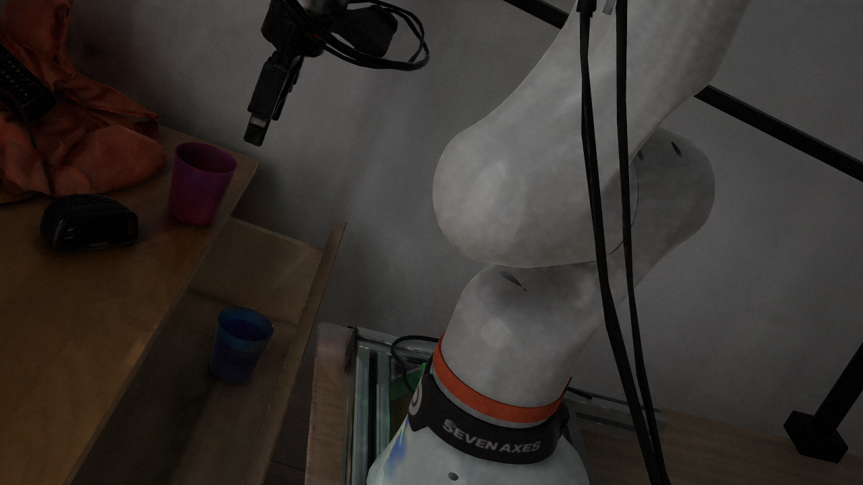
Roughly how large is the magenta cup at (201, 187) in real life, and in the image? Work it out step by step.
Real size ≈ 10.4 cm
Opposite edges: (196, 225), (208, 144)
Size in the image = sqrt((208 - 196)^2 + (225 - 144)^2) = 82 px
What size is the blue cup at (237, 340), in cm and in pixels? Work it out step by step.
Real size ≈ 10.2 cm
Opposite edges: (219, 377), (253, 309)
Size in the image = sqrt((253 - 219)^2 + (377 - 309)^2) = 76 px
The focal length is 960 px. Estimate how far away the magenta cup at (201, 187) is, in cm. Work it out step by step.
Depth = focal length * real size / size in the image = 960 * 10.4 / 82 = 121.8 cm
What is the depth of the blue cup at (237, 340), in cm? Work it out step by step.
Depth = focal length * real size / size in the image = 960 * 10.2 / 76 = 128.8 cm
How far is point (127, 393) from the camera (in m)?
1.213
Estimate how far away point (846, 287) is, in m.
1.462
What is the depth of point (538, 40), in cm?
132.6
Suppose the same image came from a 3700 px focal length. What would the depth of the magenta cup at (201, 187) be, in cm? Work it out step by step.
Depth = focal length * real size / size in the image = 3700 * 10.4 / 82 = 469.3 cm
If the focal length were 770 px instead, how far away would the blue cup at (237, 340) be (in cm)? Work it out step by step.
Depth = focal length * real size / size in the image = 770 * 10.2 / 76 = 103.3 cm
